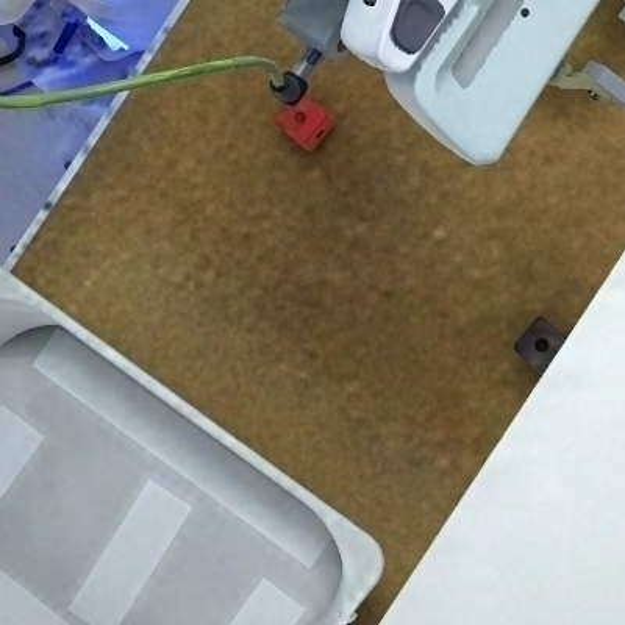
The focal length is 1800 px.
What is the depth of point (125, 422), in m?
1.489
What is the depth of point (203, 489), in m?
1.477
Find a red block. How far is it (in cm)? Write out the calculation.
Pixel: (302, 117)
Edges: (290, 137), (318, 104)
Apparent span = √((318 − 290)² + (137 − 104)²) = 43 px
Actual span ≈ 3.5 cm
Distance from the camera = focal length × actual span / apparent span = 1800 × 3.5 / 43 = 146.5 cm
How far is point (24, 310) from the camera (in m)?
1.441
